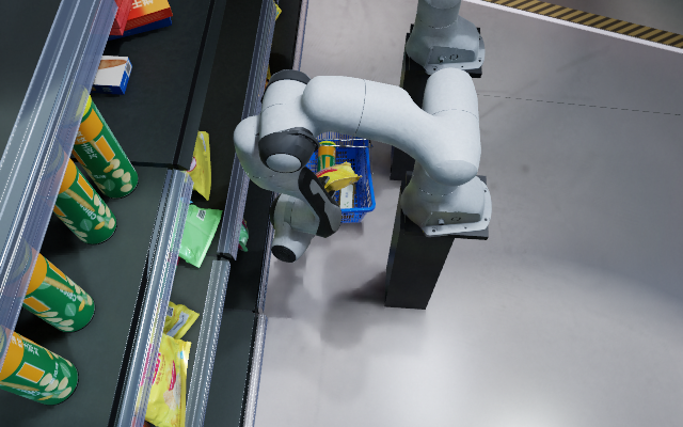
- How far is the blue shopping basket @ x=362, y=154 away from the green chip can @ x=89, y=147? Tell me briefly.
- Approximately 1.37 m.
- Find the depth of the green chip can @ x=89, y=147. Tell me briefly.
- It's roughly 0.89 m from the lens.
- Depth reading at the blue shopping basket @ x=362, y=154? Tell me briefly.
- About 2.18 m from the camera.
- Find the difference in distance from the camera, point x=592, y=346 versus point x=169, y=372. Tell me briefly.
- My estimate is 0.76 m.
